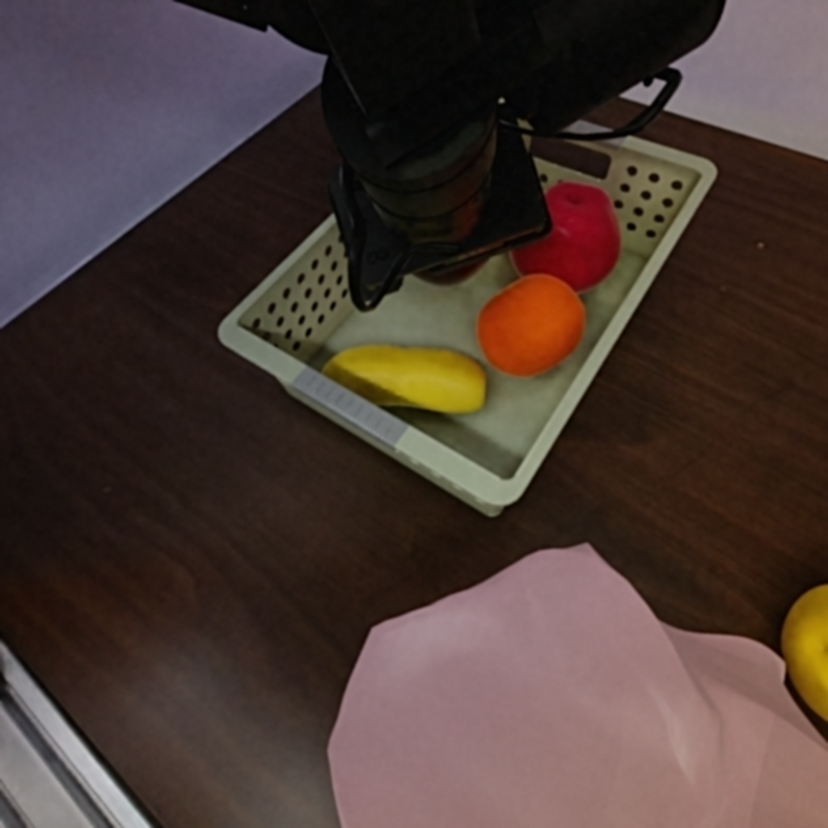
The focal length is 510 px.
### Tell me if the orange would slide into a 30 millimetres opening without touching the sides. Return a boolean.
false

